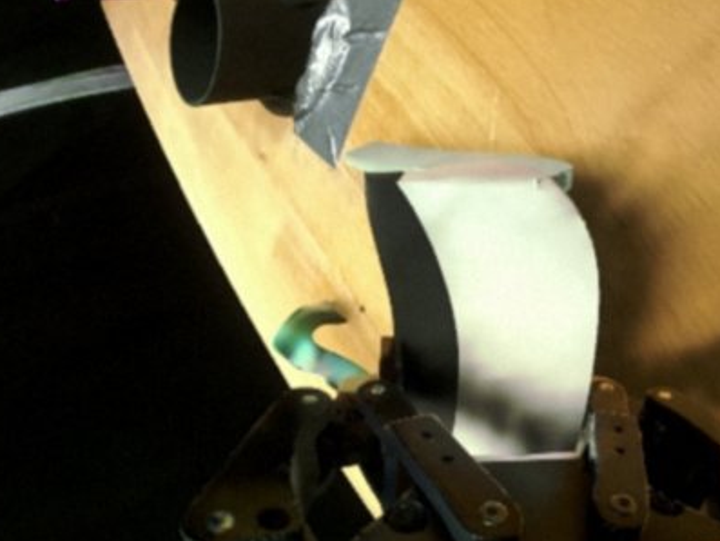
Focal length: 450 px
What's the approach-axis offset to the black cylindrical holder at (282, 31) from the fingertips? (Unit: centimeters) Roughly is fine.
Looking down the gripper's axis, the fingertips are behind the black cylindrical holder at (282, 31) by 9 cm.

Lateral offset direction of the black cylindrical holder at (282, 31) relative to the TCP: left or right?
In the photo, the black cylindrical holder at (282, 31) is found to the left of the gripper.

